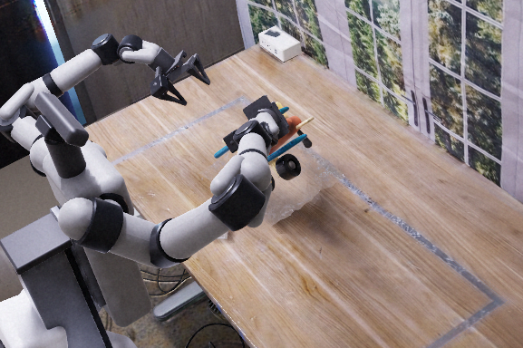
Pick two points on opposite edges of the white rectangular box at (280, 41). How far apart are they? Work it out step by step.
Physical size ≈ 8.2 cm
Endpoints: (272, 54), (287, 33)
Size in the image = √((287 - 272)² + (54 - 33)²) = 26 px
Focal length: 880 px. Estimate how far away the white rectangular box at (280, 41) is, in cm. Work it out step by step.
Depth = focal length × physical size / size in the image = 880 × 8.2 / 26 = 277.5 cm
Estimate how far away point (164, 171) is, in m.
2.44
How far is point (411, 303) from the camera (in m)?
1.95
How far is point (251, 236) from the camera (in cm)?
219.0
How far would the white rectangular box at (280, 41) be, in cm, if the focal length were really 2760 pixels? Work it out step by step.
Depth = focal length × physical size / size in the image = 2760 × 8.2 / 26 = 870.5 cm
